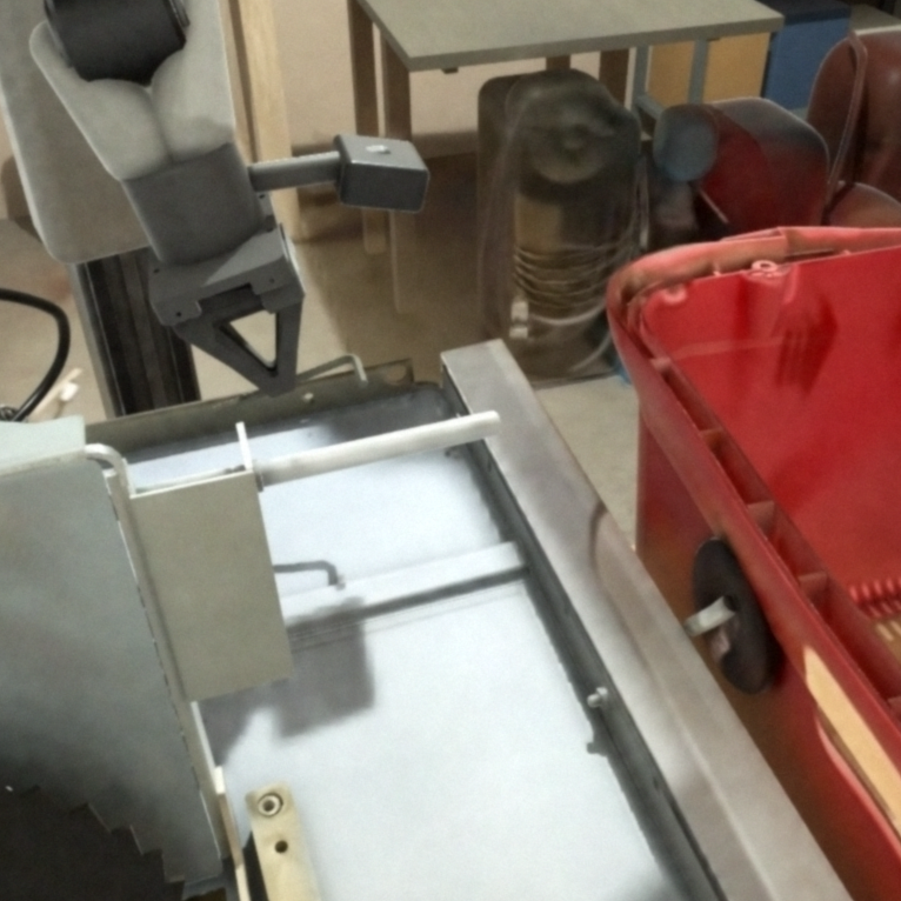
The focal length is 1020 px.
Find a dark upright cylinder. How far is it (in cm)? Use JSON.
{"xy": [529, 164], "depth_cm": 198.9}
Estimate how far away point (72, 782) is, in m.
0.374
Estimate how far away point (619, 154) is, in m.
2.015
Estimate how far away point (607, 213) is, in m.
2.085
